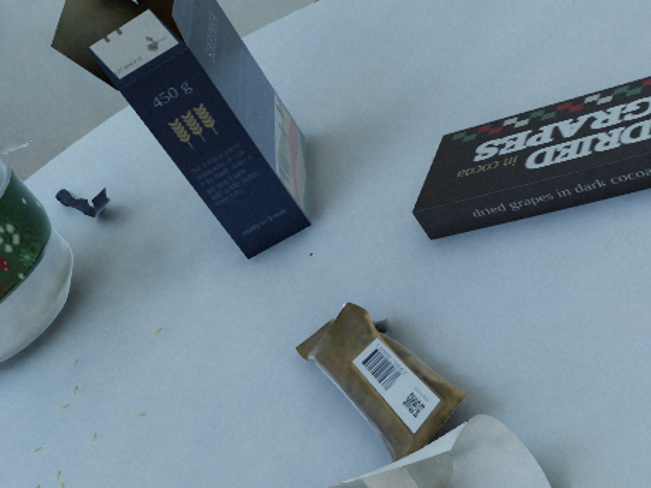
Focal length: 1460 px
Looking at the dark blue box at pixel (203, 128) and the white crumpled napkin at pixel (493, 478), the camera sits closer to the white crumpled napkin.
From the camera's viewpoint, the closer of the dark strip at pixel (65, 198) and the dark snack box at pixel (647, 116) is the dark snack box.
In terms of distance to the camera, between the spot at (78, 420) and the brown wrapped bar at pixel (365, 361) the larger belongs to the spot at (78, 420).
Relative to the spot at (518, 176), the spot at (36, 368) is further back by 0.17 m.
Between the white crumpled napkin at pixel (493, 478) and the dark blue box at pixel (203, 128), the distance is 0.30 m.
